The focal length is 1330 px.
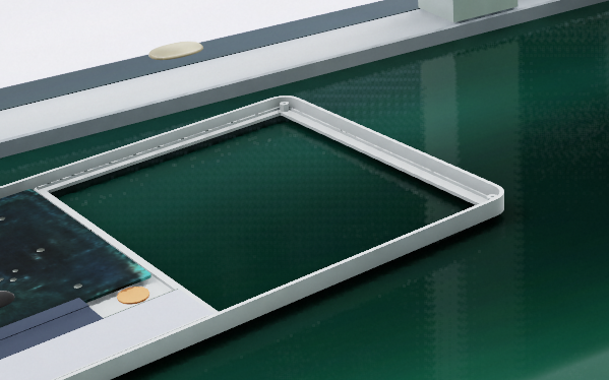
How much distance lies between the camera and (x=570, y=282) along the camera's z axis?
1.700 feet

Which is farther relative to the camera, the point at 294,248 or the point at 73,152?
the point at 73,152

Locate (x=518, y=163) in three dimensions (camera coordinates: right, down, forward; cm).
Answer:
(10.0, -1.3, 62.3)

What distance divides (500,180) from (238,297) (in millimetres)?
148

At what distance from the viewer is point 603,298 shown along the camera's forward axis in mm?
506

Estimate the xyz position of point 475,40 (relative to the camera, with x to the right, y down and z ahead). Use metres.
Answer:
(0.100, -0.088, 0.784)

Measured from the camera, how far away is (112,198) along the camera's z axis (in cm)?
62.2

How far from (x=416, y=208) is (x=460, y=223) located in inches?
1.39

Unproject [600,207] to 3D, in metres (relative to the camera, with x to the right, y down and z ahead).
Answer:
(0.128, 0.008, 0.575)

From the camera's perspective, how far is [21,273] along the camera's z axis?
0.54 m

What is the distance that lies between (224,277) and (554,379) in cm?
14.9

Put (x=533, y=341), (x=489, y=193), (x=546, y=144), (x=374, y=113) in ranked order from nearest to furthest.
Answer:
(x=533, y=341) < (x=489, y=193) < (x=546, y=144) < (x=374, y=113)

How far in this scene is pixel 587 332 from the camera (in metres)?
0.48

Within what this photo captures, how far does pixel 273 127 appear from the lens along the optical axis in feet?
2.25

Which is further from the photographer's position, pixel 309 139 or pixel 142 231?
pixel 309 139

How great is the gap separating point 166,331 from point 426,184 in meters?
0.17

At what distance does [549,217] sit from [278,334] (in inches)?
5.54

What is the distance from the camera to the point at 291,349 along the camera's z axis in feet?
1.61

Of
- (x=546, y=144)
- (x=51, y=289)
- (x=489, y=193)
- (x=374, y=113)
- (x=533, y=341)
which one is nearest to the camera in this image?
(x=533, y=341)

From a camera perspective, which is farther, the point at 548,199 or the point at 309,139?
the point at 309,139

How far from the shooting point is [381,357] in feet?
1.58

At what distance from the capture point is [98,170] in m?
0.64

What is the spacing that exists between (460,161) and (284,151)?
88 millimetres
